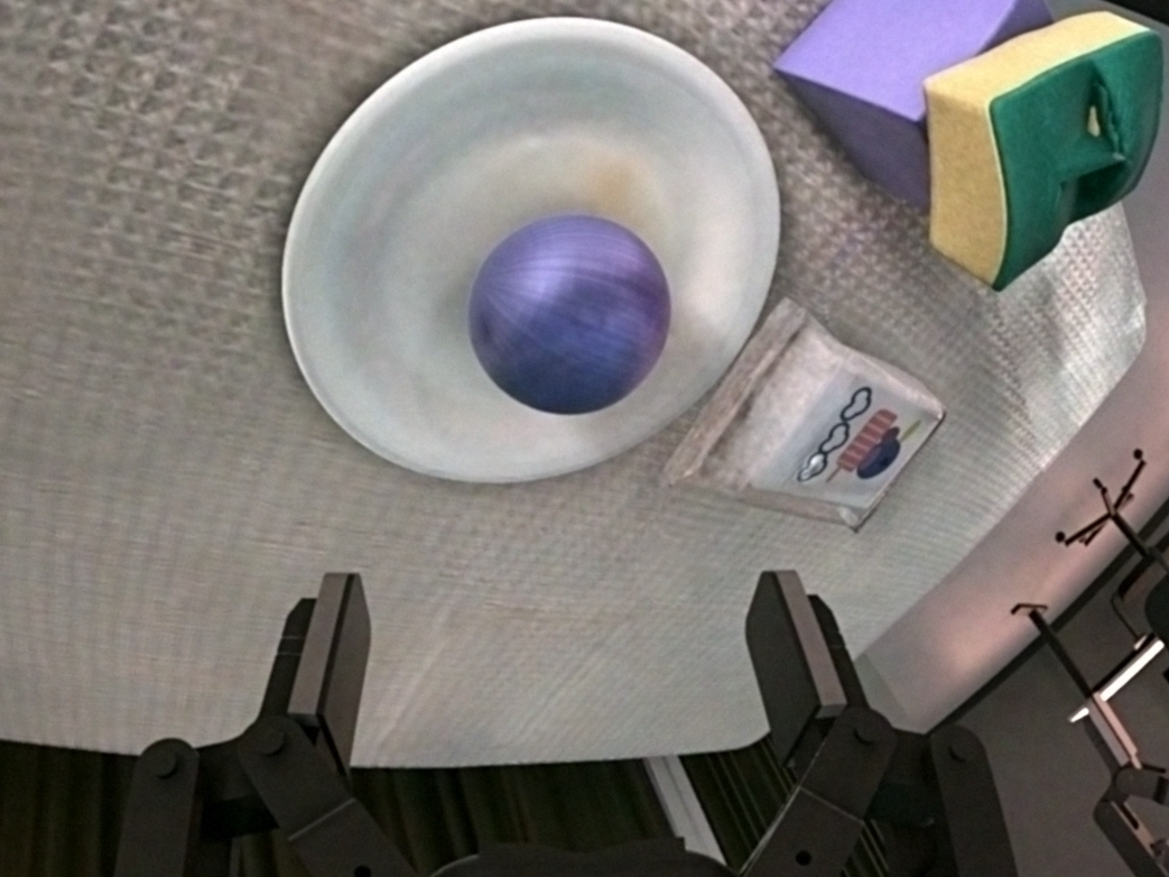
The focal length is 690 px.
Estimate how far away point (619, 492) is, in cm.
32.1
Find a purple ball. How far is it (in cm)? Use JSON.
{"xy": [541, 302], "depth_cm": 17.6}
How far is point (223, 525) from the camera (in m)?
0.266
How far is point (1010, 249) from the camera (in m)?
0.139
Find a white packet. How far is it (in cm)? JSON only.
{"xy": [827, 428], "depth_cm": 28.7}
